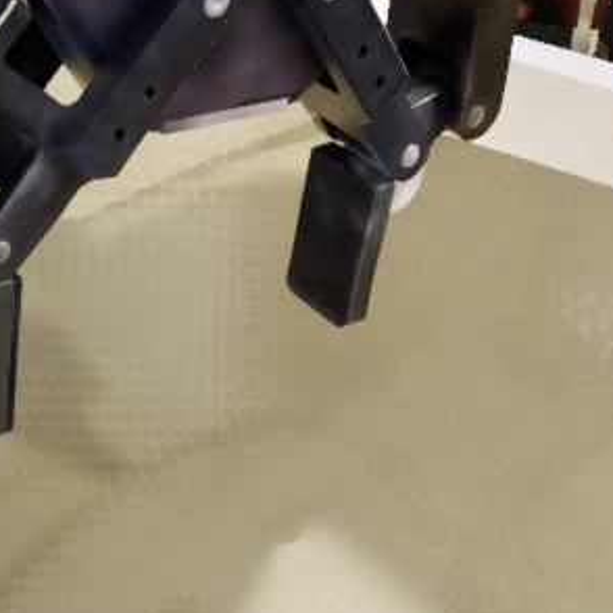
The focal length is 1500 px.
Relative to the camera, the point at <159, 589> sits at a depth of 14.7 inches.
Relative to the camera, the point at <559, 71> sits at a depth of 24.8 inches.
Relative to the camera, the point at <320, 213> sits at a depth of 13.4 inches.
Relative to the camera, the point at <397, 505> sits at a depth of 15.7 inches.
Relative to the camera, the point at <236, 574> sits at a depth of 14.9 inches.
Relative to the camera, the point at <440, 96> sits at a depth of 12.9 inches.
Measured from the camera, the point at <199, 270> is 18.1 inches away.
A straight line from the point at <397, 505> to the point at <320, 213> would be 3.8 inches long.
